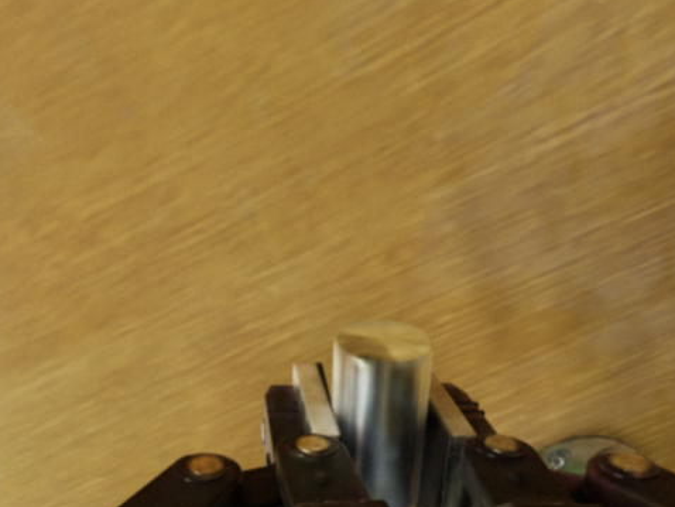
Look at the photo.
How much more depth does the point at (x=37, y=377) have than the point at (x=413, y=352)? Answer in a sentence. It's 44 millimeters farther away.
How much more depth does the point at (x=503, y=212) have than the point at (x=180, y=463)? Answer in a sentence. It's 79 millimeters farther away.
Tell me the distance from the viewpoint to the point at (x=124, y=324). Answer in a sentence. The point at (x=124, y=324) sits about 177 millimeters away.
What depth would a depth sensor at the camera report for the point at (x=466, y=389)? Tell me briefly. Around 206 millimeters.
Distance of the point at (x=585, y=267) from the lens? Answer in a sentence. I'd say 200 millimeters.
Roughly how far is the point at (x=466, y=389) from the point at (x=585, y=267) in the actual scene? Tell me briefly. approx 43 millimeters
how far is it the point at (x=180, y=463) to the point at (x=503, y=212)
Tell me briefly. Estimated: 110 millimeters.
